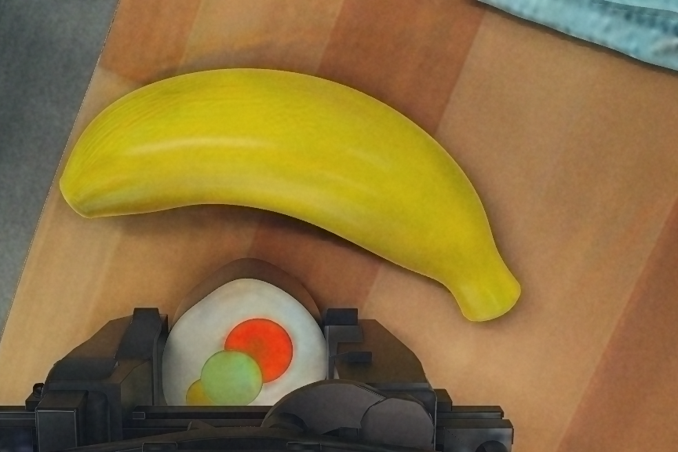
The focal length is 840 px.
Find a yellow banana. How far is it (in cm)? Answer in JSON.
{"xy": [380, 179], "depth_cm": 16.6}
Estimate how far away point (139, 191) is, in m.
0.168
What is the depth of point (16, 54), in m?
0.705
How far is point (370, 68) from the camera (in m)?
0.189
